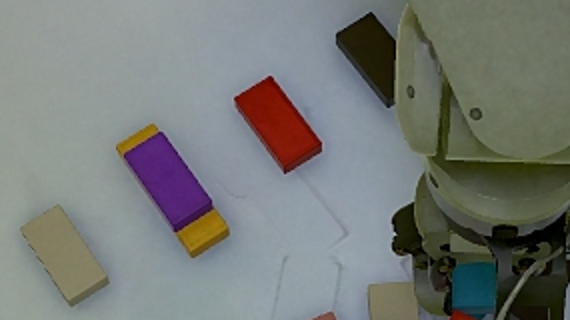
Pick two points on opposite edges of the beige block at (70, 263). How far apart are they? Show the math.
True span ~ 6.2 cm
Edges: (38, 216), (91, 295)
Span in pixels = sqrt((91 - 38)**2 + (295 - 216)**2) = 95 px
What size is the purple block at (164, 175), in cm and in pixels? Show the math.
True span ~ 6.2 cm
Edges: (141, 142), (195, 220)
Span in pixels = sqrt((195 - 141)**2 + (220 - 142)**2) = 95 px
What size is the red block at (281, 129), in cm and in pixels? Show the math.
True span ~ 6.1 cm
Edges: (250, 88), (305, 161)
Span in pixels = sqrt((305 - 250)**2 + (161 - 88)**2) = 91 px
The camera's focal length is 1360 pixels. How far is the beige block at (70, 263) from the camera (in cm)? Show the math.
Depth = focal length * true span / span in pixels = 1360 * 6.2 / 95 = 88.8 cm
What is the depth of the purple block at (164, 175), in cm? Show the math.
Depth = focal length * true span / span in pixels = 1360 * 6.2 / 95 = 88.8 cm
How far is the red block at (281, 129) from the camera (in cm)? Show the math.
Depth = focal length * true span / span in pixels = 1360 * 6.1 / 91 = 91.2 cm
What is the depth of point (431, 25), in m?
0.511
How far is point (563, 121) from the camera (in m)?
0.523
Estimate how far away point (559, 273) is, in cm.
64.9
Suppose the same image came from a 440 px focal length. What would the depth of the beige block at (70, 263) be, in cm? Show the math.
Depth = focal length * true span / span in pixels = 440 * 6.2 / 95 = 28.7 cm
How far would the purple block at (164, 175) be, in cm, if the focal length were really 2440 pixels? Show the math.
Depth = focal length * true span / span in pixels = 2440 * 6.2 / 95 = 159.2 cm
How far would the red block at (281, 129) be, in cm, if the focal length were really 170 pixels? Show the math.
Depth = focal length * true span / span in pixels = 170 * 6.1 / 91 = 11.4 cm
